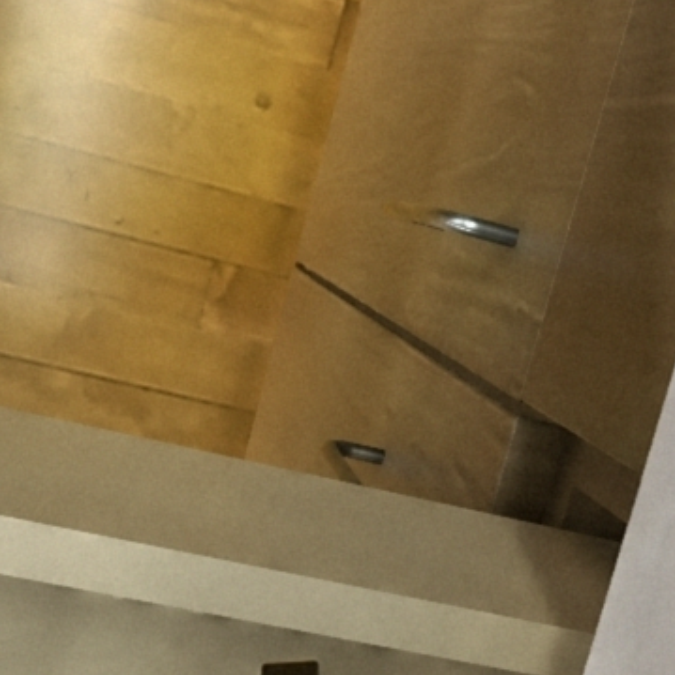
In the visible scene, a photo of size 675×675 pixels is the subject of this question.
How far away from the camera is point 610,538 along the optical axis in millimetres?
404

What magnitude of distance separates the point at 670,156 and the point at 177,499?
159 millimetres

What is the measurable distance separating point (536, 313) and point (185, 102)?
0.662m

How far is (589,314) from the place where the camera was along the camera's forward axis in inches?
14.39

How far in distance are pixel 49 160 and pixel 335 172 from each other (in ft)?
0.879

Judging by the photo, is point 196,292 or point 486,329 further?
point 196,292

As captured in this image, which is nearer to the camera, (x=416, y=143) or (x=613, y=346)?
(x=613, y=346)

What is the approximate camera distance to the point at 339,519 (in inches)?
12.74

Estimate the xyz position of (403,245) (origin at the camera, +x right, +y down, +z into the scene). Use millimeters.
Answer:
(32, -45, 617)

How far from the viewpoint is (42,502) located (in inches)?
10.64

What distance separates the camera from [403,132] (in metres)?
0.680

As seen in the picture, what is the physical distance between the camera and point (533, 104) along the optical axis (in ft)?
1.534

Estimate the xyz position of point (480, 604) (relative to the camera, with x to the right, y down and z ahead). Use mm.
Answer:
(32, 60, 280)

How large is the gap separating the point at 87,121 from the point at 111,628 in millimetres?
710

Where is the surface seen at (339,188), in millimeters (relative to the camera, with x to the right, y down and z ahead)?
(1, -98, 835)

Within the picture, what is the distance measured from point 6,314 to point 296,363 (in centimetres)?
29.9

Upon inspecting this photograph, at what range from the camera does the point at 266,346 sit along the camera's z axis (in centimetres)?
105.7

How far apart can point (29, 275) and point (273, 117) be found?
234 mm

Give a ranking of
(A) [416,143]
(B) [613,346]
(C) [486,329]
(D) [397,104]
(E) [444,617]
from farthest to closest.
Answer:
(D) [397,104]
(A) [416,143]
(C) [486,329]
(B) [613,346]
(E) [444,617]

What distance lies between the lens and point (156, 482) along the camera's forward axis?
0.313m

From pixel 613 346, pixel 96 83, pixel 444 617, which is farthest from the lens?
pixel 96 83

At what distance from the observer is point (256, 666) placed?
367mm

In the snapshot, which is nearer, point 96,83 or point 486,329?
point 486,329
